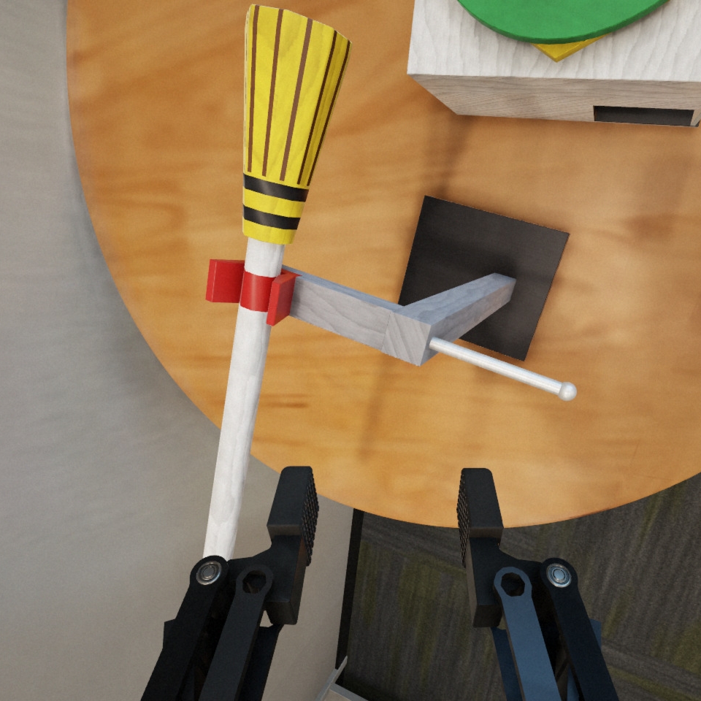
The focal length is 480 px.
the stand at (468, 258) left/right from fingers: Right: 1.8 inches
tool tip to the broom at (299, 55): 4.7 inches
the surface at (267, 266) horizontal side vs hand: Left
the surface at (289, 128) left-right relation to gripper: Left
